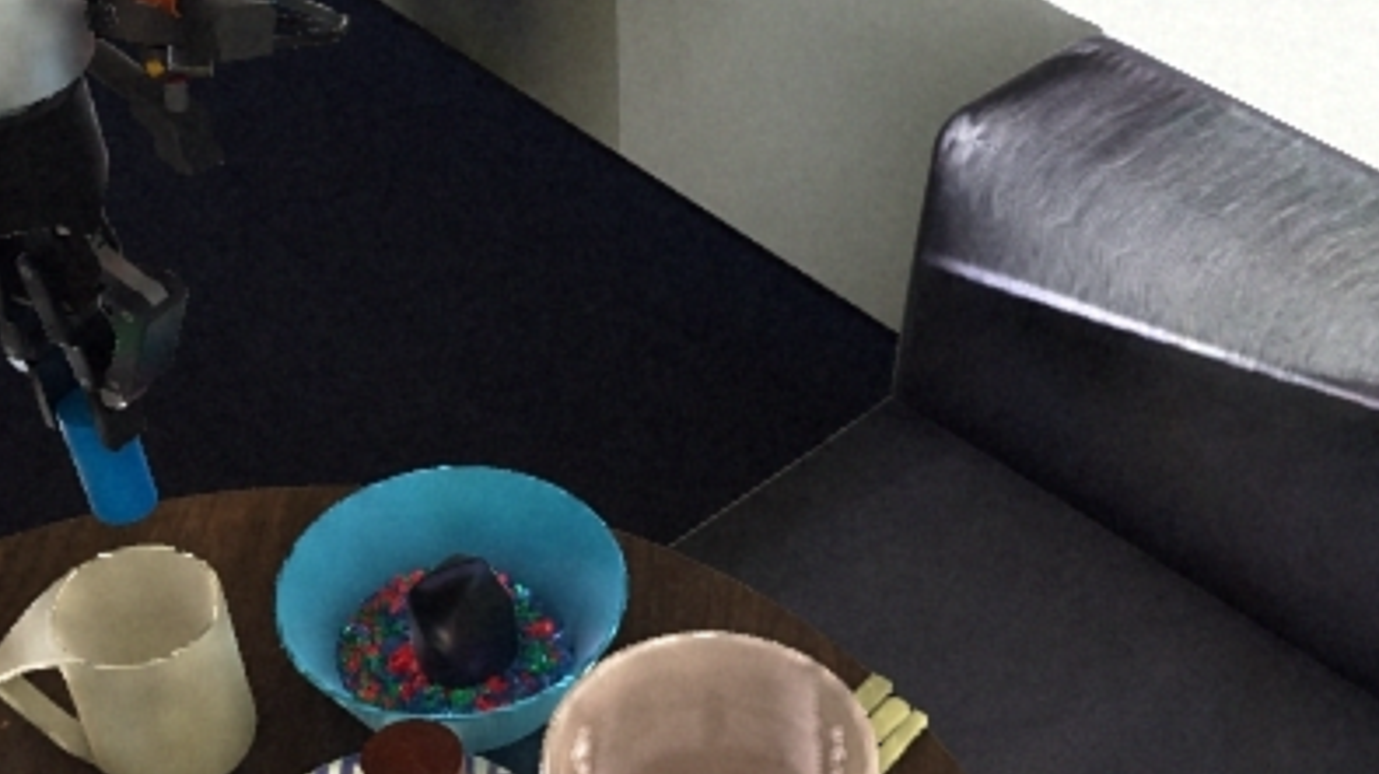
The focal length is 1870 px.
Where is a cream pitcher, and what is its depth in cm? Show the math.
Position in the image: (148, 691)
Endpoints: (52, 588), (247, 748)
Span in the image = sqrt((247 - 52)^2 + (748 - 588)^2) = 252 px
Real span: about 12.0 cm
Depth = focal length * real span / span in the image = 1870 * 12.0 / 252 = 89.0 cm
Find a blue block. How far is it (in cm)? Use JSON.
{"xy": [127, 495], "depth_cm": 85.8}
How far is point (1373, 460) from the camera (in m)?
1.767
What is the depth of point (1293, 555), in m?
1.877
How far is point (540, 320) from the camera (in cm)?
279.0
